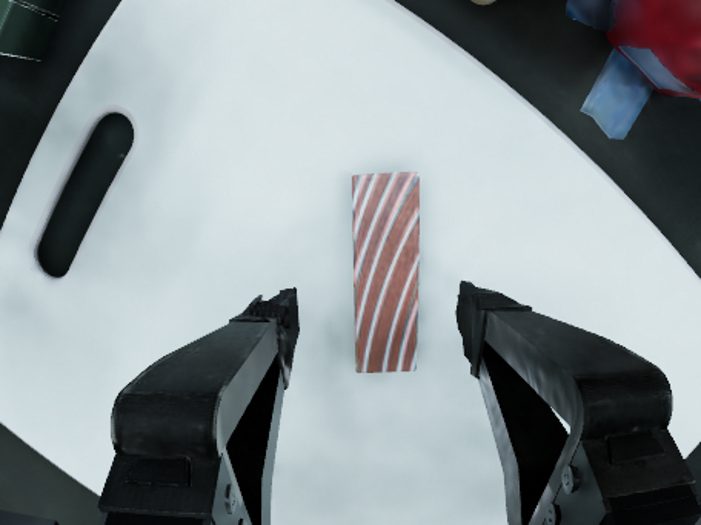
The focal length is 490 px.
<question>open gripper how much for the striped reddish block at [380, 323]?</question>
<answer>Looks like 2.4 centimetres.</answer>
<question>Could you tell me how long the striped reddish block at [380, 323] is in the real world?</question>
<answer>Around 7.6 centimetres long.</answer>
